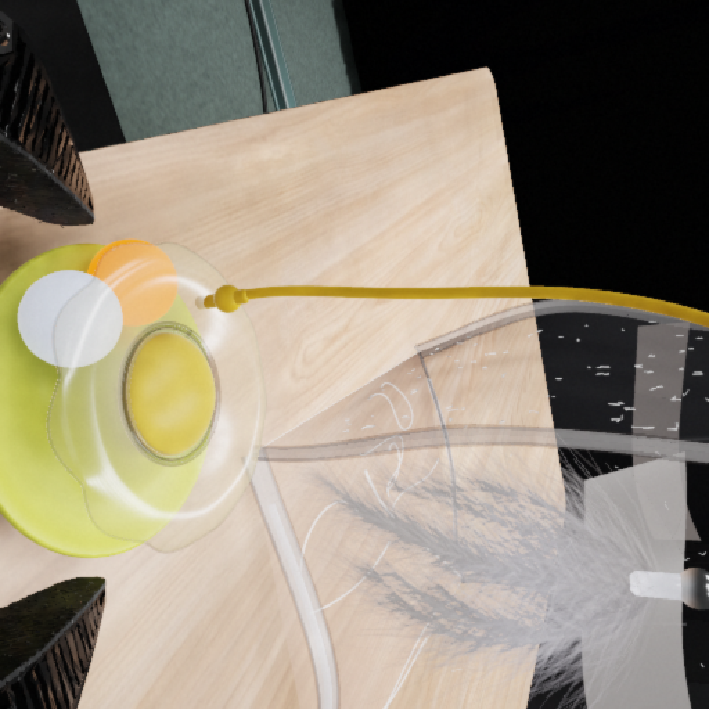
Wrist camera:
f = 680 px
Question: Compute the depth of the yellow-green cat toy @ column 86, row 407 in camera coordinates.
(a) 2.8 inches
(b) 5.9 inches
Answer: b

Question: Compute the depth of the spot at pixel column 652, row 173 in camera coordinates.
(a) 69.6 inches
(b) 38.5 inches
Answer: a

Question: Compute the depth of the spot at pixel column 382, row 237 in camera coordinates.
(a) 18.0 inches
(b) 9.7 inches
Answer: a

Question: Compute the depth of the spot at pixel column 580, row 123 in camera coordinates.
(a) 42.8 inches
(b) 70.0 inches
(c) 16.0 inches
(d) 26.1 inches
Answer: b

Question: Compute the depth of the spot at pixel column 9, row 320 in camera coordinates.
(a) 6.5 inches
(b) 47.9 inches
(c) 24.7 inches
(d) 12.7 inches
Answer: a

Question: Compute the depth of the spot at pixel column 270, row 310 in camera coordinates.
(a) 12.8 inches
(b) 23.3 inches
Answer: a

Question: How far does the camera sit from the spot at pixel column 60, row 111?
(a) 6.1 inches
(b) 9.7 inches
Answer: a

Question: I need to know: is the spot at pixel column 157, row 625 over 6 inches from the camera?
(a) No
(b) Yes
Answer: b

